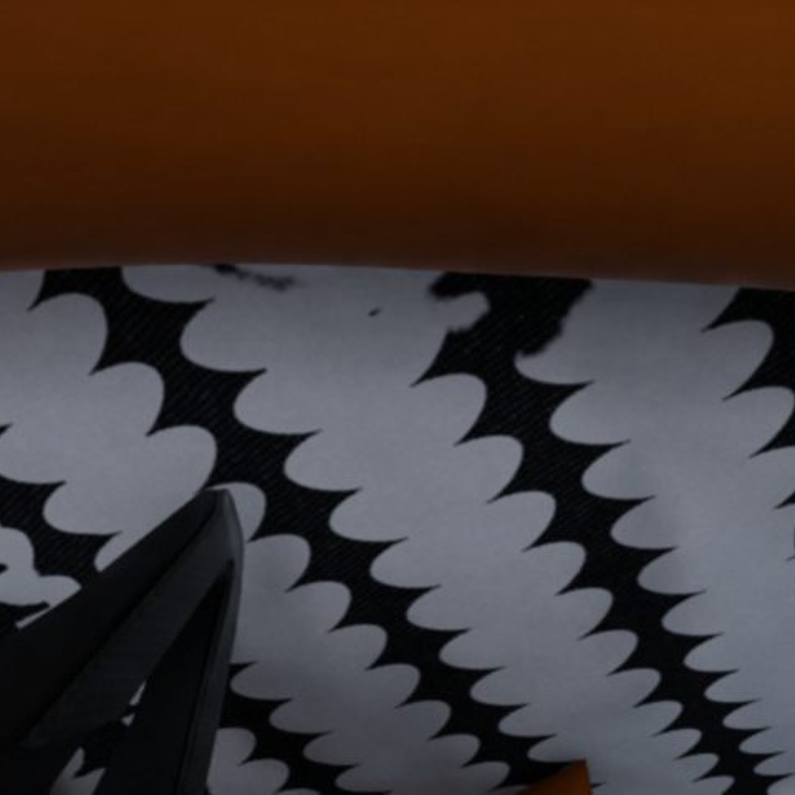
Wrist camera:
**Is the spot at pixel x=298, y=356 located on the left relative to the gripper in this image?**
Yep.

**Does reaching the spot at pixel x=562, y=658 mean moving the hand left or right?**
right

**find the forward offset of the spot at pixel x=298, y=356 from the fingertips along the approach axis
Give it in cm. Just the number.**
5.9

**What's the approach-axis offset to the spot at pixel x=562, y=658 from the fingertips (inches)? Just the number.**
2.1

